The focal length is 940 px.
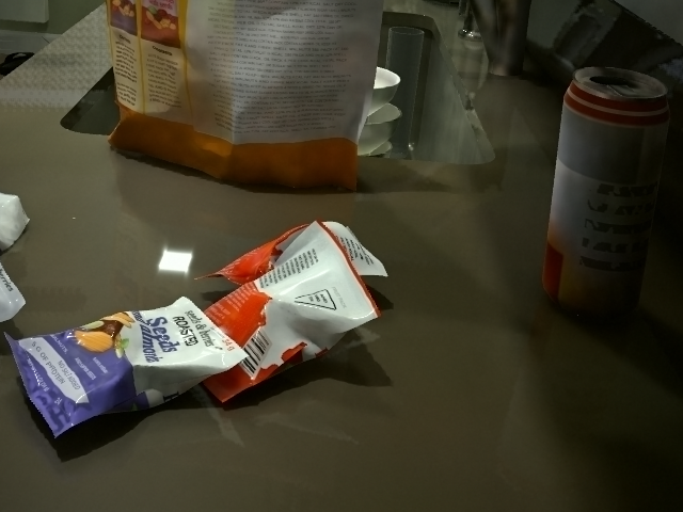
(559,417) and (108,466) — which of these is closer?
(108,466)

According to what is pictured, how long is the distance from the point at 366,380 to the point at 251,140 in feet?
0.898

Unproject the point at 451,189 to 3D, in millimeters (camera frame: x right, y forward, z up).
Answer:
(90, 767, 54)

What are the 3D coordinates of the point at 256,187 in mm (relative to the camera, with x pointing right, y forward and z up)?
(-66, 734, 54)

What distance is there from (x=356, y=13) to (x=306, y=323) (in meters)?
0.284

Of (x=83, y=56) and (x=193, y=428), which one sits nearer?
(x=193, y=428)

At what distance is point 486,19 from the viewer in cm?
112.7

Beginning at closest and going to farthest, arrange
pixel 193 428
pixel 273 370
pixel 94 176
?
pixel 193 428, pixel 273 370, pixel 94 176

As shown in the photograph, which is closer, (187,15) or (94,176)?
(187,15)

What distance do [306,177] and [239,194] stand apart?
0.182 feet

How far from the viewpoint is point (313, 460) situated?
427mm

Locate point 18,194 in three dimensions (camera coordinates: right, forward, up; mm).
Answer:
(-235, 679, 45)

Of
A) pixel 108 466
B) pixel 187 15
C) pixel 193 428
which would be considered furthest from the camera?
pixel 187 15

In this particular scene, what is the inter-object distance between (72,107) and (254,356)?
19.89 inches

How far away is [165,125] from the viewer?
2.399 ft

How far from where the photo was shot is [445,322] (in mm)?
558

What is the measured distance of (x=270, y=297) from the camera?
0.484 m

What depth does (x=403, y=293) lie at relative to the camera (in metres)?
0.587

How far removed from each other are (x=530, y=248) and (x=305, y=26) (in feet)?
0.735

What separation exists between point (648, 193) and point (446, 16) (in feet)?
3.280

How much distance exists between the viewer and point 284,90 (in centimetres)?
68.1

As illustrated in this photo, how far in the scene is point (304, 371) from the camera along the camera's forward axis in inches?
19.47

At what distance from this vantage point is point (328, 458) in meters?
0.429
